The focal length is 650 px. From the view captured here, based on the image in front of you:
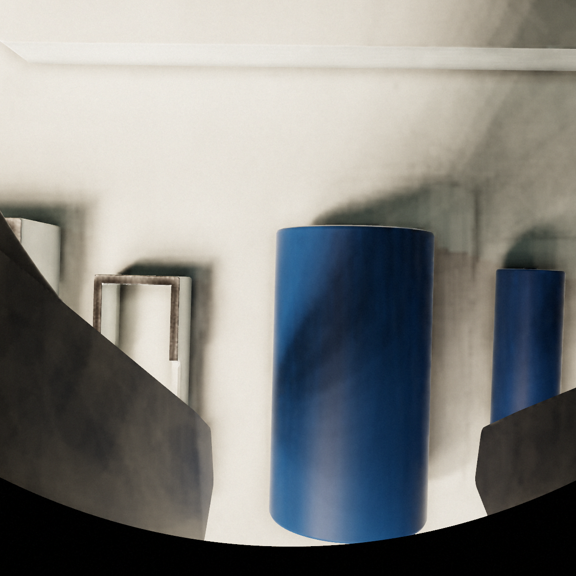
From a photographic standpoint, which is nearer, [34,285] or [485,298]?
[34,285]

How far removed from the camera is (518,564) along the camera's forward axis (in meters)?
0.017

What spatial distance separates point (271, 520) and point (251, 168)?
0.082 metres

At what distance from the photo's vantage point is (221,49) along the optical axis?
141mm

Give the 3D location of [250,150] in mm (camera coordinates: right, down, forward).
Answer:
(-9, -32, 152)

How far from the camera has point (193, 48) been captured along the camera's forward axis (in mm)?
141

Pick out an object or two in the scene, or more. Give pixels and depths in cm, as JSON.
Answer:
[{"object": "large blue cylinder", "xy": [342, 394], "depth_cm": 11.9}]

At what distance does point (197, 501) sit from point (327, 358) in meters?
0.037

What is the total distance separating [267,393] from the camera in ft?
0.500

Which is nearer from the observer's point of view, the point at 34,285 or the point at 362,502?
the point at 34,285

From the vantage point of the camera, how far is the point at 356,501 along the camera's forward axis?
0.119 meters

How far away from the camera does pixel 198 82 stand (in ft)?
0.501

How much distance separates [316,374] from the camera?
0.121 meters

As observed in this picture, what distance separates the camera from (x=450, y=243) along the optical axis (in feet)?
0.492

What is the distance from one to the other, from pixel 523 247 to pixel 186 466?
9.8cm

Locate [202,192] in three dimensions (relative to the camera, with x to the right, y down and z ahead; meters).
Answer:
(-0.020, -0.022, 0.153)

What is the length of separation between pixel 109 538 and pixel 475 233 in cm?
14.3

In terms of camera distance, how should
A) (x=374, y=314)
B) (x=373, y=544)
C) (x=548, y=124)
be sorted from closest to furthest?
1. (x=373, y=544)
2. (x=374, y=314)
3. (x=548, y=124)
